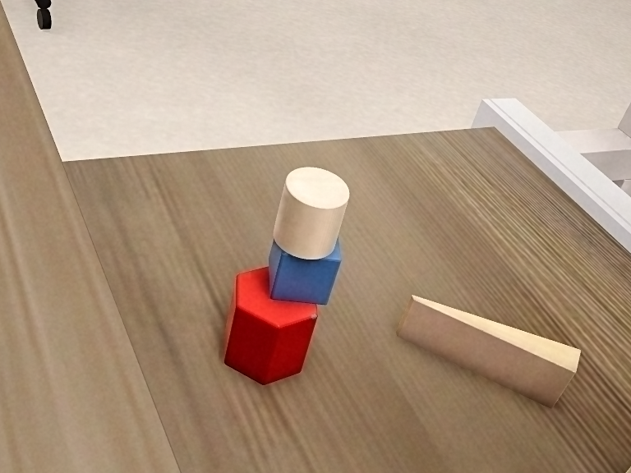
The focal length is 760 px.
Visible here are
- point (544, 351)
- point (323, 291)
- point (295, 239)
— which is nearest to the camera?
point (295, 239)

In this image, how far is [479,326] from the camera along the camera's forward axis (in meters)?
0.392

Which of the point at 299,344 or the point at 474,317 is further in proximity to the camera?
the point at 474,317

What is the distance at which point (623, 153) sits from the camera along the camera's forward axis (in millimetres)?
786

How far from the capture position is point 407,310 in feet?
1.327

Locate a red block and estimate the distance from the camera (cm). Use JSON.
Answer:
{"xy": [256, 338], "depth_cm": 35.3}

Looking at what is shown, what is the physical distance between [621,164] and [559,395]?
0.475 m

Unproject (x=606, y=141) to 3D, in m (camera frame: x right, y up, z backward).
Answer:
(0.298, 0.097, -0.788)

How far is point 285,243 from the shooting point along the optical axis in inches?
13.26

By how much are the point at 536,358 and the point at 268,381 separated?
0.444 feet

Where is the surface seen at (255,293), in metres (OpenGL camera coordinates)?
(-0.028, -0.027, -0.357)

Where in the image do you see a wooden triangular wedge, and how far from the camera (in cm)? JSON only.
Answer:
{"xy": [523, 372], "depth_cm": 39.4}

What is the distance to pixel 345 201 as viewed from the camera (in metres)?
0.328

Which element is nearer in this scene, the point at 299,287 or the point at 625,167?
the point at 299,287

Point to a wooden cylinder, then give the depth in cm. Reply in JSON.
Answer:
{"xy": [314, 222], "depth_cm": 32.5}

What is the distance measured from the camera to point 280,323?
0.345 m

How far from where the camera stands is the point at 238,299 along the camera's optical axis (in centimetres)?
35.2

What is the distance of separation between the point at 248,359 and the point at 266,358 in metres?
0.011

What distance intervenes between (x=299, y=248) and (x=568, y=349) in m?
0.158

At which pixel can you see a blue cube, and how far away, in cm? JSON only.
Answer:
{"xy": [314, 279], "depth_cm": 35.0}

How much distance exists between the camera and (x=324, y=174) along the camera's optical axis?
34.0cm
